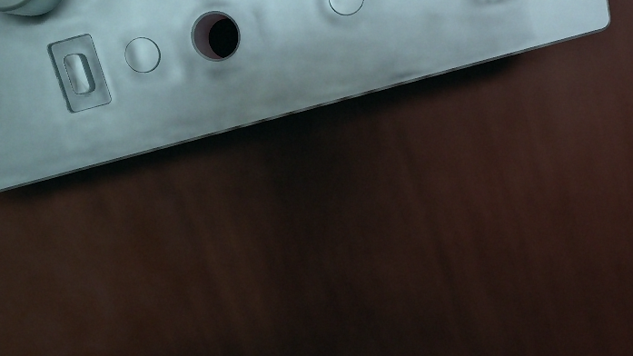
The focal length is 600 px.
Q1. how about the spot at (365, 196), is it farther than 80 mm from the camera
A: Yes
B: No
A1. A: Yes

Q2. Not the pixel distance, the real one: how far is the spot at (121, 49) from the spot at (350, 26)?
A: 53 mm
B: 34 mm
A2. B: 34 mm

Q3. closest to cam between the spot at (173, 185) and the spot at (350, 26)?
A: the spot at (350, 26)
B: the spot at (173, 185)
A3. A: the spot at (350, 26)

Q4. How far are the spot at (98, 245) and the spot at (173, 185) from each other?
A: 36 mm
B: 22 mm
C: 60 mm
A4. B: 22 mm

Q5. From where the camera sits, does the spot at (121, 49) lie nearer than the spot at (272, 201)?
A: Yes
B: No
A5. A: Yes

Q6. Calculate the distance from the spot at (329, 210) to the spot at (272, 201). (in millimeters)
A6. 12 mm

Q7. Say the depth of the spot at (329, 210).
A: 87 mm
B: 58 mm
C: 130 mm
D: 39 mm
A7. C: 130 mm

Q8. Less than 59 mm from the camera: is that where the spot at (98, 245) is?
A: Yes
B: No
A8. B: No

